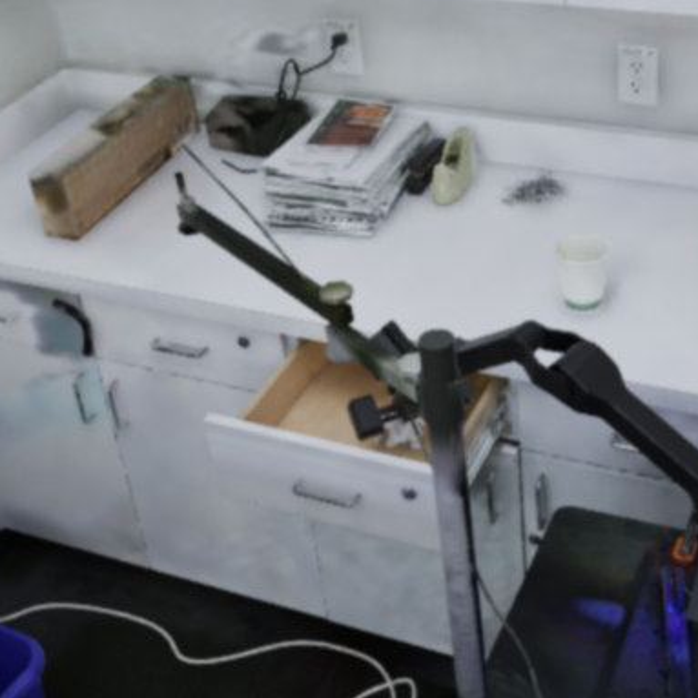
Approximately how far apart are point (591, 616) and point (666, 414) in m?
0.413

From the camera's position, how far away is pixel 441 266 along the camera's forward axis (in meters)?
2.221

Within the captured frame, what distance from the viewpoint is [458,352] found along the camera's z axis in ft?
5.797

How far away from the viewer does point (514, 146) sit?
247.1 centimetres

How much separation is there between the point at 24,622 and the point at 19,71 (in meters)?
1.169

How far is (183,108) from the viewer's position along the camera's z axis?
2.679m

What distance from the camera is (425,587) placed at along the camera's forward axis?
7.957 ft

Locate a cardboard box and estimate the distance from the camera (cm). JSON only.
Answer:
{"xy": [124, 130], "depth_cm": 250.5}

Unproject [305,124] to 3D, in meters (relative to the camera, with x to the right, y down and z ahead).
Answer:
(-0.089, -0.456, 2.623)

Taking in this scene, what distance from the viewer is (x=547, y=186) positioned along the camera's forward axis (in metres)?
2.394

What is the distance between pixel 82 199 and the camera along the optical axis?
242.0cm

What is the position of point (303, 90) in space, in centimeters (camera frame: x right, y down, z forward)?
(-9.4, -53.2, 264.5)

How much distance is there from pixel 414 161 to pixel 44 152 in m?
0.838

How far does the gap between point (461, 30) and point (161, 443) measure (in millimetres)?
977

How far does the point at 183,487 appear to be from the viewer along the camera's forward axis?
8.468 ft

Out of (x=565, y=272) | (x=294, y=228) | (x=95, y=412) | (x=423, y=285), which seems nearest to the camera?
(x=565, y=272)

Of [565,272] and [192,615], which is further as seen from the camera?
[192,615]

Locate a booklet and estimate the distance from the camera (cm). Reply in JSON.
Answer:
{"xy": [345, 123], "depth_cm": 248.2}

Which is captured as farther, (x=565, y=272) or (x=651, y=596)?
(x=565, y=272)
